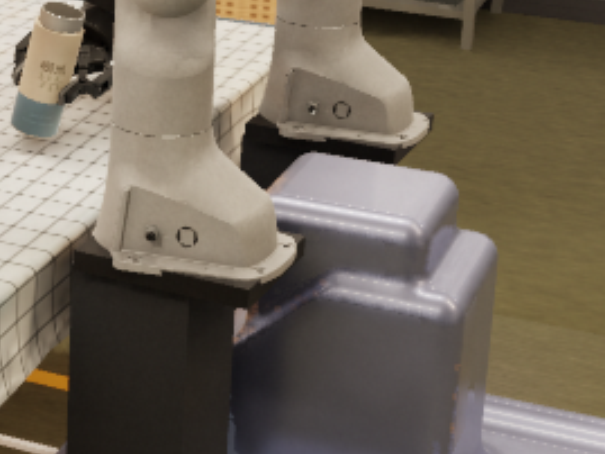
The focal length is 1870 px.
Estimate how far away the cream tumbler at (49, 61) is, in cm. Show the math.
Physical size ≈ 17.6 cm
Edge pixels: (31, 136), (65, 2)
Size in pixels = √((65 − 31)² + (136 − 2)²) = 138 px
Distance = focal length × physical size / size in pixels = 1870 × 17.6 / 138 = 238.5 cm
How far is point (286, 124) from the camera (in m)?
2.437
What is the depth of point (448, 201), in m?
2.214
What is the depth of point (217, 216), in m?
1.973
